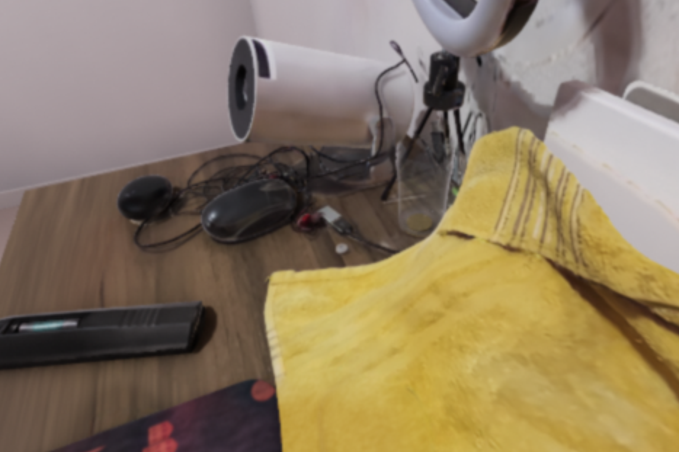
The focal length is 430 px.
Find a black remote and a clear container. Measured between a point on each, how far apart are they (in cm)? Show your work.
Black remote: at (140, 340), depth: about 32.3 cm
Clear container: at (423, 159), depth: about 42.7 cm
Gap across the image: about 27.2 cm
Depth gap = 42.7 - 32.3 = 10.4 cm
Total distance = sqrt(gap across the image^2 + depth gap^2) = sqrt(27.2^2 + 10.4^2) = 29.1 cm
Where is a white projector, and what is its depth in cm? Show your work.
Location: (349, 121)
Edges: (228, 86), (379, 114)
Span in pixels = sqrt((379 - 228)^2 + (114 - 86)^2) = 154 px
Physical span: about 15.6 cm
Distance from the camera = focal length * physical span / span in pixels = 430 * 15.6 / 154 = 43.6 cm
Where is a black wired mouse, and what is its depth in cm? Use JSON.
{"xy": [276, 198], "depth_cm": 44.0}
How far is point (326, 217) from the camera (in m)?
0.444
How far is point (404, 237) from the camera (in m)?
0.431
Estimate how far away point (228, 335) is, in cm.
34.4
